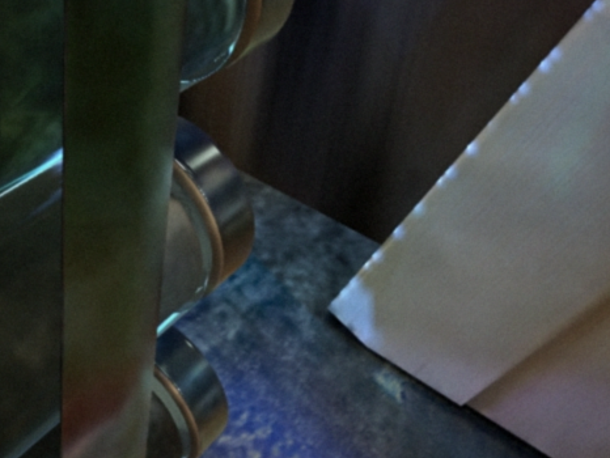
- Where along the depth axis is the spot at (528, 439), counting from the camera?
(a) 15.5 inches
(b) 88.0 inches
(c) 49.3 inches
(d) 27.6 inches
- a
- What distance separates the spot at (72, 244) from the camera?
(a) 2.1 inches
(b) 4.4 inches
(c) 9.5 inches
(d) 20.3 inches
- b
- Tell me the distance from the viewpoint to the spot at (560, 335).
(a) 27.9 inches
(b) 7.3 inches
(c) 3.8 inches
(d) 14.3 inches
- d
